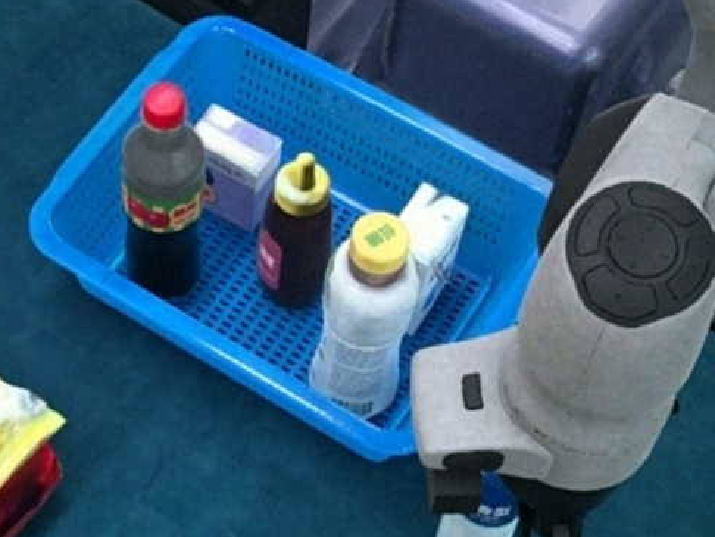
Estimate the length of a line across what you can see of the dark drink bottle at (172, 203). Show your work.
True span ≈ 6.0 cm
Edges: (123, 203), (204, 203)
Span in the image = 204 − 123 = 81 px
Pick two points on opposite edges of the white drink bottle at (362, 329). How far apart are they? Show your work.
True span ≈ 5.7 cm
Edges: (323, 322), (401, 337)
Span in the image = √((401 − 323)² + (337 − 322)²) = 79 px
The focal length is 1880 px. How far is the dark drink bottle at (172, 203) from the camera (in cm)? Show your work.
Distance from the camera = focal length × true span ÷ span in the image = 1880 × 6.0 ÷ 81 = 139.3 cm
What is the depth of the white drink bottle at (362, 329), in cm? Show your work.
Distance from the camera = focal length × true span ÷ span in the image = 1880 × 5.7 ÷ 79 = 135.6 cm
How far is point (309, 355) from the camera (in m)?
1.46
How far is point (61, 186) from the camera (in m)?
1.42
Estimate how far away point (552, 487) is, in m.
1.00
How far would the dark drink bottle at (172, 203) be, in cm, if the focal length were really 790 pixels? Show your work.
Distance from the camera = focal length × true span ÷ span in the image = 790 × 6.0 ÷ 81 = 58.5 cm
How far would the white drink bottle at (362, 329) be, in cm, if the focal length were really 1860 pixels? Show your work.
Distance from the camera = focal length × true span ÷ span in the image = 1860 × 5.7 ÷ 79 = 134.2 cm
